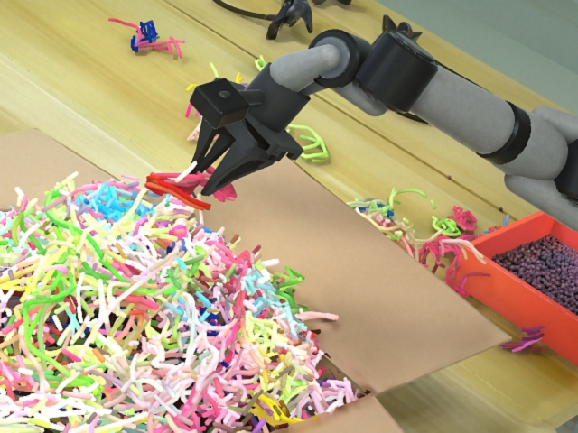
Straight-line distance, the purple strands at (533, 338) to the spot at (564, 209)? -> ~0.44 meters
how far is it the spot at (346, 391) to the spot at (481, 107) -> ~0.32 meters
How far is it from the spot at (517, 251) over to the spot at (243, 168)? -> ~0.74 meters
Checking: how far is the purple strands at (533, 338) from my camera right now? -> ~2.13 meters
